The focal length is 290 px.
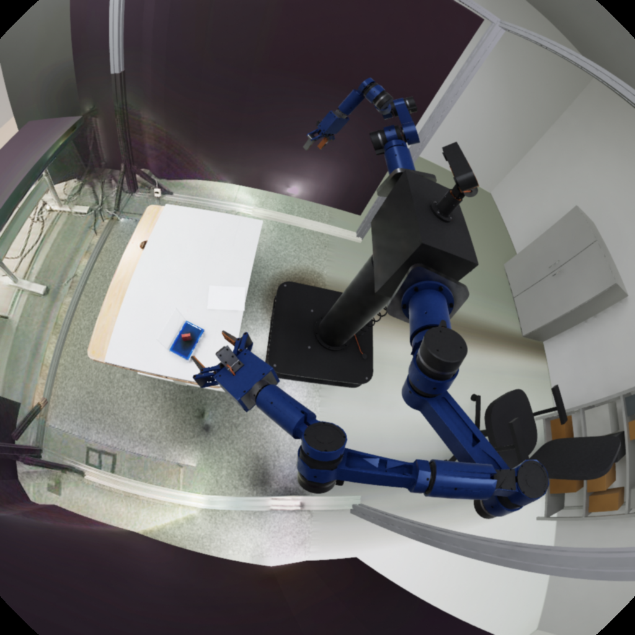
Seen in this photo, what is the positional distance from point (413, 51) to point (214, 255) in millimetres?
1604

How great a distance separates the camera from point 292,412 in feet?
1.312

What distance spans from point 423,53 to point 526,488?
1.971 metres

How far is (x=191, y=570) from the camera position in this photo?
0.852 m

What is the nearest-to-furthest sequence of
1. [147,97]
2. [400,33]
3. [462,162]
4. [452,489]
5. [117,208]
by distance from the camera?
[452,489] < [462,162] < [400,33] < [147,97] < [117,208]

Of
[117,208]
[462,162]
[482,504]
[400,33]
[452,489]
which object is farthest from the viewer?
[117,208]

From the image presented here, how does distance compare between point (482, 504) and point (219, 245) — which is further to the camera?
point (219, 245)

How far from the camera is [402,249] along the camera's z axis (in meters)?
0.691

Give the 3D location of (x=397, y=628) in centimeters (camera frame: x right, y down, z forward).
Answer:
(26.2, 102.4, 53.5)

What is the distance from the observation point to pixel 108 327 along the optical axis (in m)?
0.936

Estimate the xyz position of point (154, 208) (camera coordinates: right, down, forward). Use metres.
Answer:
(-0.805, -0.539, 1.210)

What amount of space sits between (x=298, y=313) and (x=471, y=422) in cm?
104.6

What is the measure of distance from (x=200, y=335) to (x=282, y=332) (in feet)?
1.443

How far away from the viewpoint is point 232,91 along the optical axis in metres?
1.405

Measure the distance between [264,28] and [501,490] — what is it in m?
2.087

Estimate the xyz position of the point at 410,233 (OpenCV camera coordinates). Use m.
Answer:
(0.226, -0.204, 0.664)

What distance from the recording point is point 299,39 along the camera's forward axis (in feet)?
3.634

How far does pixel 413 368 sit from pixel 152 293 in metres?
1.000

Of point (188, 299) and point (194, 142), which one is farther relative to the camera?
point (194, 142)

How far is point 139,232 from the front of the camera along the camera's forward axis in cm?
113.5

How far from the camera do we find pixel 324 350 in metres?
1.388

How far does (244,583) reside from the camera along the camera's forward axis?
0.872m

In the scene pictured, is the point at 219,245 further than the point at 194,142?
No
